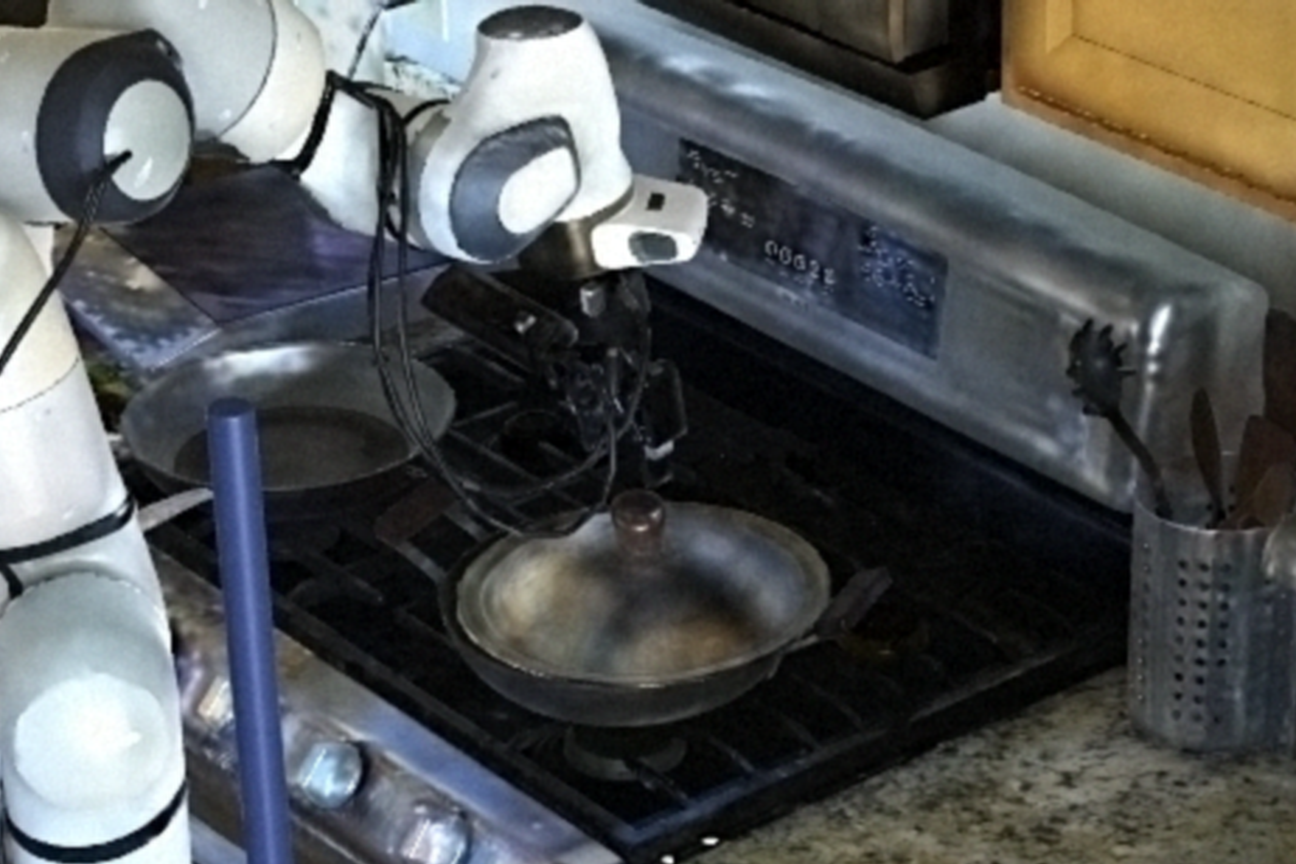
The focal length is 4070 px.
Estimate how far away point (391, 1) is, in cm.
377.2
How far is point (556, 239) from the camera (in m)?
2.705
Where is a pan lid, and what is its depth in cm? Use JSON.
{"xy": [559, 615], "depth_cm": 285.3}
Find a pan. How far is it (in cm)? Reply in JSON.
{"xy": [587, 705], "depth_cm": 282.6}
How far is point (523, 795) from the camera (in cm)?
284.6
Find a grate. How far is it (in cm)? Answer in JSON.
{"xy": [848, 747], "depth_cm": 287.0}
